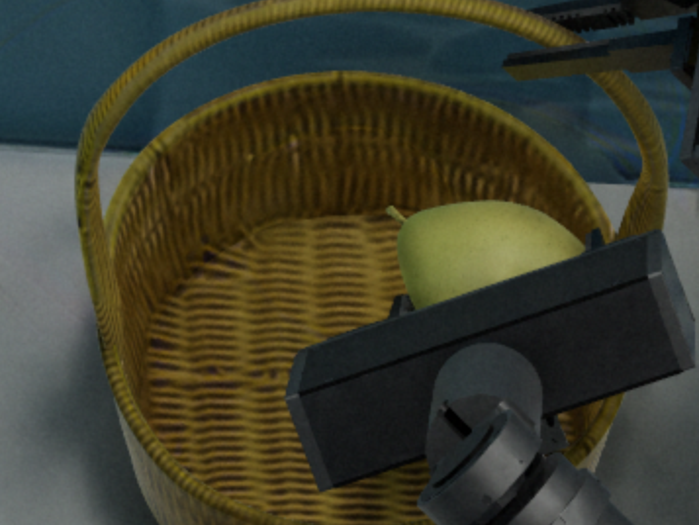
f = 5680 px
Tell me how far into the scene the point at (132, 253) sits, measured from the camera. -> Approximately 2.58m
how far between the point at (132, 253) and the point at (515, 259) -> Approximately 0.23m
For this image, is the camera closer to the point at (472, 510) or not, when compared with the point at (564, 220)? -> Yes
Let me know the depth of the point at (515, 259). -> Approximately 2.42m
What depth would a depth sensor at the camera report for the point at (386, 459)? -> Approximately 2.29m
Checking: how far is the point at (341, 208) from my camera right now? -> Approximately 2.65m
